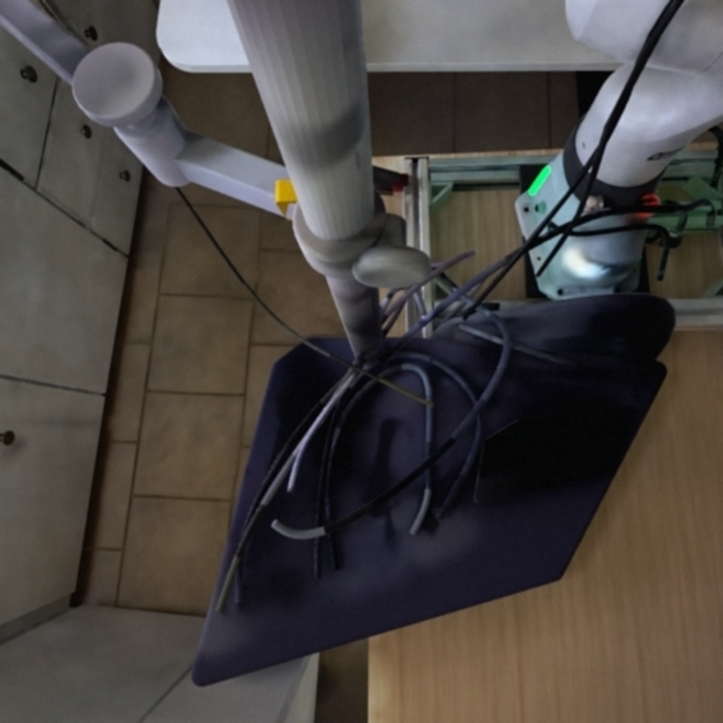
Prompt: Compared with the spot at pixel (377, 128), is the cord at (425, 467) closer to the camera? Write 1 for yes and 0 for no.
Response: 1

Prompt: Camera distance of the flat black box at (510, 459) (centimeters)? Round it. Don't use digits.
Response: Sixty centimetres

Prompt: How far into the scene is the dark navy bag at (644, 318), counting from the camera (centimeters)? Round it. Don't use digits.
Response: Sixty-five centimetres

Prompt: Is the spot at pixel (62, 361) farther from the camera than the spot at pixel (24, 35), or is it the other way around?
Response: The spot at pixel (62, 361)

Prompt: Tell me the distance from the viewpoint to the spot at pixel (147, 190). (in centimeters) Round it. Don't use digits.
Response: One hundred sixty-seven centimetres

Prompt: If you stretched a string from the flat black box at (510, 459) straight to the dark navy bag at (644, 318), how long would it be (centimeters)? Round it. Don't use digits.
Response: Twenty-six centimetres

